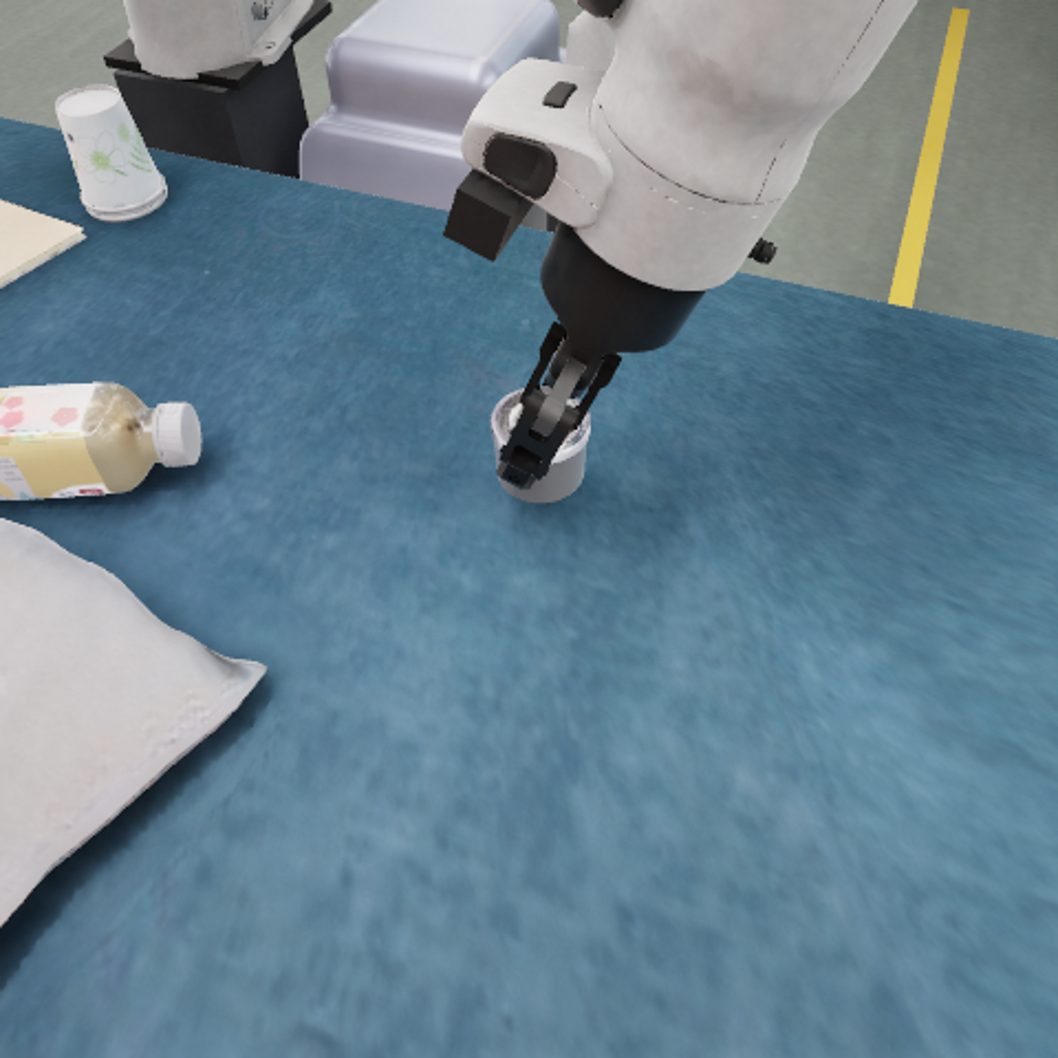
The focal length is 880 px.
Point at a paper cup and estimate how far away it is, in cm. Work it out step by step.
Location: (87, 115)
Edge pixels: (73, 158), (140, 138)
Size in pixels = sqrt((140 - 73)^2 + (158 - 138)^2) = 70 px
Real size ≈ 5.7 cm
Depth = focal length * real size / size in pixels = 880 * 5.7 / 70 = 71.7 cm
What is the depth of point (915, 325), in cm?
66.3
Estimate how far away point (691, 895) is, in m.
0.42
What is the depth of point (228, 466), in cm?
59.2
